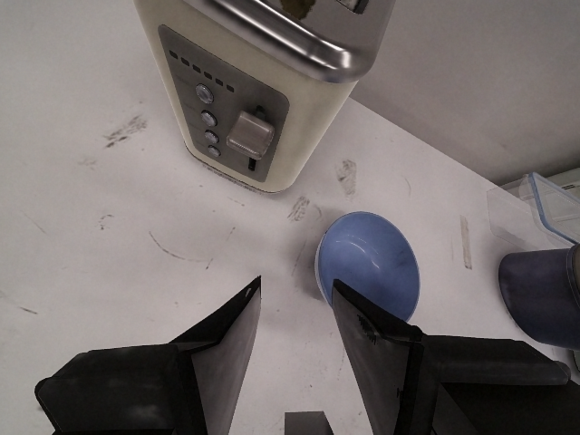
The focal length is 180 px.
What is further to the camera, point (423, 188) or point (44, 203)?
point (423, 188)

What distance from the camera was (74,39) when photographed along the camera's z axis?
0.793ft

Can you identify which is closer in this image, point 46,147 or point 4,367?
point 4,367

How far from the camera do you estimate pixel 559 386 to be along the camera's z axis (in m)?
0.041

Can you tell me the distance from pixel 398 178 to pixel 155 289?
1.341ft

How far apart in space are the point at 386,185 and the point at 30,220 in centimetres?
46.1

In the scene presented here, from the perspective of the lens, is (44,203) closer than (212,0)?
No

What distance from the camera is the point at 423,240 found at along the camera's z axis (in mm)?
313

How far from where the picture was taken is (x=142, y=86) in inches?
9.82

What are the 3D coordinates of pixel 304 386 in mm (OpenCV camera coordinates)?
(16, 188, 199)

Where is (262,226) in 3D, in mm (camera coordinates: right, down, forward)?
(-37, 12, 239)

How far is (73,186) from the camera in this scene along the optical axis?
0.193 meters

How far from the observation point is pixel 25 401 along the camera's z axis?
143 mm

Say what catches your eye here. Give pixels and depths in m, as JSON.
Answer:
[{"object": "dark blue saucepan", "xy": [544, 283], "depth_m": 0.283}]

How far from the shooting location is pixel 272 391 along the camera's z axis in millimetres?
190

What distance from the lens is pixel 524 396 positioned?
39 mm

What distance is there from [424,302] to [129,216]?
41.6cm

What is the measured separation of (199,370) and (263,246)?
0.180 meters
